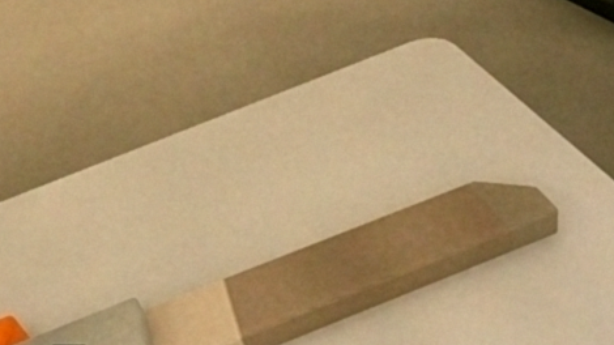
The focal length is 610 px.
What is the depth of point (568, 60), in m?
0.809
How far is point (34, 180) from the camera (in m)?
0.922
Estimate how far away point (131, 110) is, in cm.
101.7
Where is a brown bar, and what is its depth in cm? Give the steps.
Position in the image: (306, 277)
Endpoints: (336, 235), (366, 309)
Span in pixels = sqrt((366 - 336)^2 + (309 - 235)^2) = 80 px
Physical span ≈ 4.9 cm
Distance = focal length * physical span / span in pixels = 610 * 4.9 / 80 = 37.4 cm
